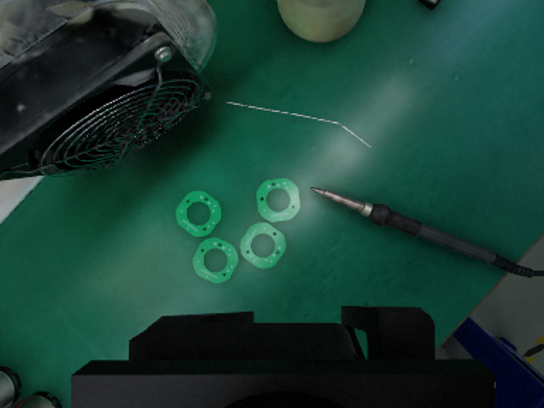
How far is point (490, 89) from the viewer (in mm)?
218

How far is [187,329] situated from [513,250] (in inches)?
11.31

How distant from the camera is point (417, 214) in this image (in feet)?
0.750

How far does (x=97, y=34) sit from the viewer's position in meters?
0.135

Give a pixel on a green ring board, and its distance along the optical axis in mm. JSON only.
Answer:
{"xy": [180, 216], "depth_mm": 261}

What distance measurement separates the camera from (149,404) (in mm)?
66

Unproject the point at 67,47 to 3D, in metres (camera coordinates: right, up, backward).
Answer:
(-0.091, 0.071, -0.130)

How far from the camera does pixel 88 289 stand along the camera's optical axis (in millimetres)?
278

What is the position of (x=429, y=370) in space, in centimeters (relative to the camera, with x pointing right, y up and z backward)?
(3.9, -4.1, -5.8)

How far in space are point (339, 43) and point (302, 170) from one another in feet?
0.423

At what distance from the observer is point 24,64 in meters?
0.128

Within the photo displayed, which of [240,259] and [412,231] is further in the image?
[240,259]

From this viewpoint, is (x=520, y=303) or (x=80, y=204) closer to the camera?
(x=80, y=204)

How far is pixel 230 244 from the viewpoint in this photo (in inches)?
9.99

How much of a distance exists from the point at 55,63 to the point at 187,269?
0.185 m

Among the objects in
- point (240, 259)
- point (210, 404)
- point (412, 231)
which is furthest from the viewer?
point (240, 259)

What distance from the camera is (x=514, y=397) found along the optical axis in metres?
0.509

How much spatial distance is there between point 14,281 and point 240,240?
0.225 meters
